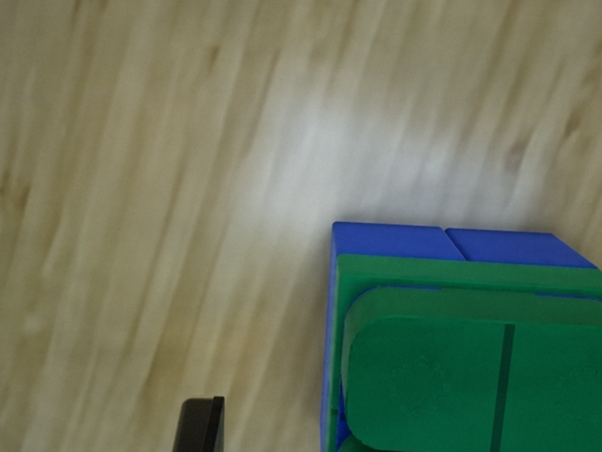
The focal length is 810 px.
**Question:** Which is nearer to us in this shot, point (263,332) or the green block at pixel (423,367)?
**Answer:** The closer one is the green block at pixel (423,367).

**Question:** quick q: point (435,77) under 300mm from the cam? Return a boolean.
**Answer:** True

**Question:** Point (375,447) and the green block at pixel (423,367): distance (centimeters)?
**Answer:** About 1.9cm.

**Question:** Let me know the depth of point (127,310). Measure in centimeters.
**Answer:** Looks like 23.3cm.

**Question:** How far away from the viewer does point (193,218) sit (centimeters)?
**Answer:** Looks like 22.7cm.

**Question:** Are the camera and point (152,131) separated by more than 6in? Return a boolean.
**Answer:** True

